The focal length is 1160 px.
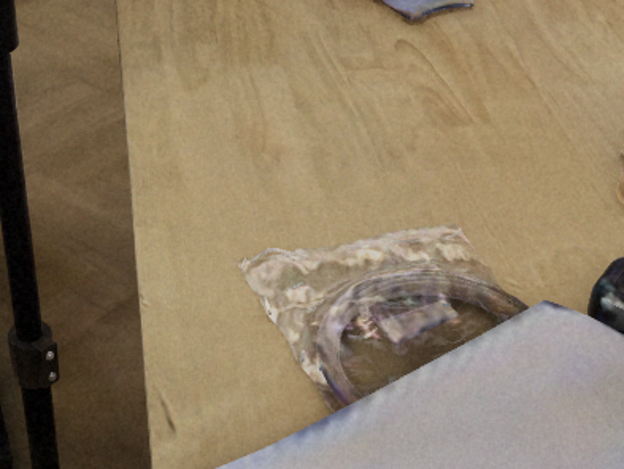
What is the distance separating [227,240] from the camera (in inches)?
31.54

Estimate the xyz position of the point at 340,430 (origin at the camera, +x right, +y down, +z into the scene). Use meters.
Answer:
(0.015, 0.108, 0.646)

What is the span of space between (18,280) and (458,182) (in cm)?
33.1

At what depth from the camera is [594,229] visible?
834 mm

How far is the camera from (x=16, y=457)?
1.504m

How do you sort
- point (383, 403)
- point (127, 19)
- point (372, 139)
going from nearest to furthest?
point (383, 403) < point (372, 139) < point (127, 19)

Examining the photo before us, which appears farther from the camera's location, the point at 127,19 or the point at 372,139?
the point at 127,19

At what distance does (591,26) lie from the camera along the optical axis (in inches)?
42.28

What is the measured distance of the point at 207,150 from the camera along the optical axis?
34.92 inches

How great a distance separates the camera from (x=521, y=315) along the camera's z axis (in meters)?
0.728

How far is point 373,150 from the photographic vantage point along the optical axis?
0.898 m

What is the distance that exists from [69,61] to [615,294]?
1763 millimetres

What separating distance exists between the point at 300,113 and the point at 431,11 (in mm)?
212

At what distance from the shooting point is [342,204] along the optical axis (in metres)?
0.842

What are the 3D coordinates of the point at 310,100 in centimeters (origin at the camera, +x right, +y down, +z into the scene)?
(-0.2, -10.9, 95.0)

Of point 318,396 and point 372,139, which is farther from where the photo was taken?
point 372,139

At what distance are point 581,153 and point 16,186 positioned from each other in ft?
1.442
